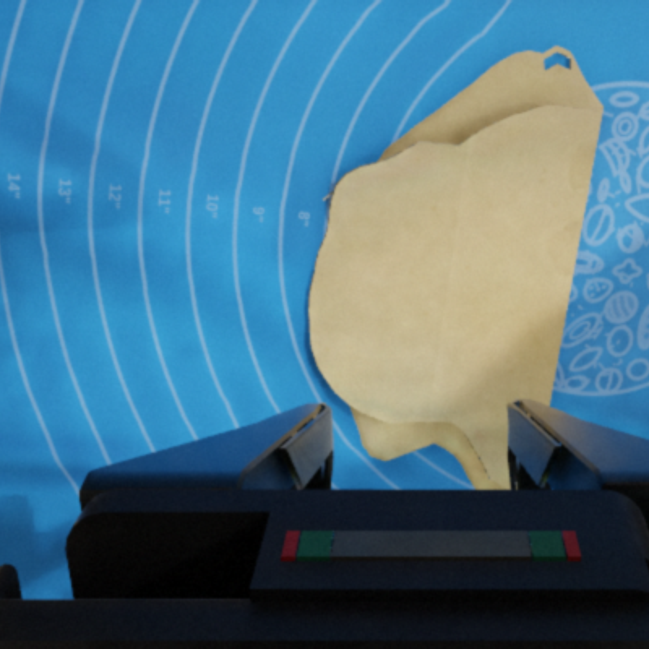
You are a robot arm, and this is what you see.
### Which way, and how far, should the hand shift sideways to be centered on the flattened dough sheet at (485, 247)?
18 mm right

### Work out how much the end effector should move sideways and vertically to point at the surface at (547, 263).
37 mm right; 5 mm up

### Could you estimate how far the surface at (328, 398) is from the fingertips of the gripper?
about 96 mm

### vertical offset of the flattened dough sheet from the tool axis in the end effector's frame?
12 mm up

### How much does the wrist need to advance for the fingertips to be even with the flattened dough sheet?
about 93 mm

### how far ahead along the gripper direction is the surface at (547, 263)
about 98 mm

